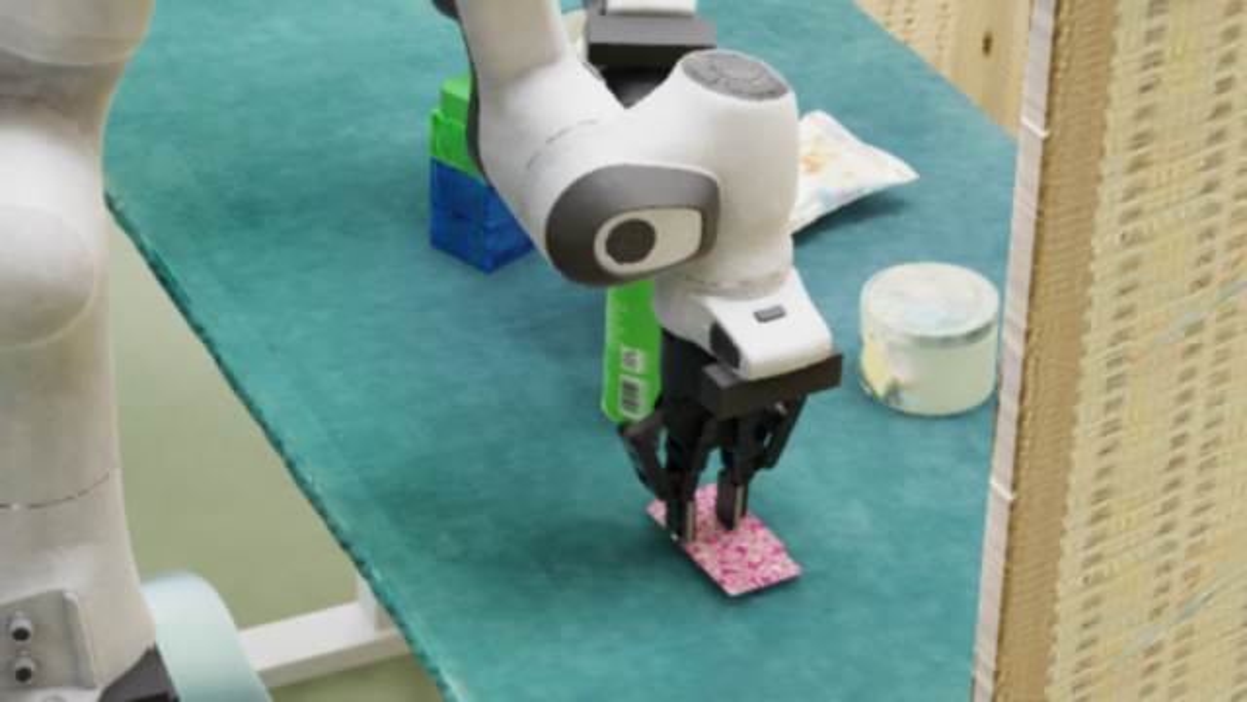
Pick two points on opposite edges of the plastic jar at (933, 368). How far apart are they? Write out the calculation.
Physical span ≈ 10.0 cm
Edge pixels: (857, 364), (995, 372)
Span in pixels = sqrt((995 - 857)^2 + (372 - 364)^2) = 138 px
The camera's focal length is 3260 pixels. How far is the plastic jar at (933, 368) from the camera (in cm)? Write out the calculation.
Depth = focal length * physical span / span in pixels = 3260 * 10.0 / 138 = 236.2 cm
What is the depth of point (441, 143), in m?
2.458
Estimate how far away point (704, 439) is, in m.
2.129
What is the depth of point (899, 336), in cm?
231.0
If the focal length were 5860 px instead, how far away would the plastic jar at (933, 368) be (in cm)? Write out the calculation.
Depth = focal length * physical span / span in pixels = 5860 * 10.0 / 138 = 424.6 cm
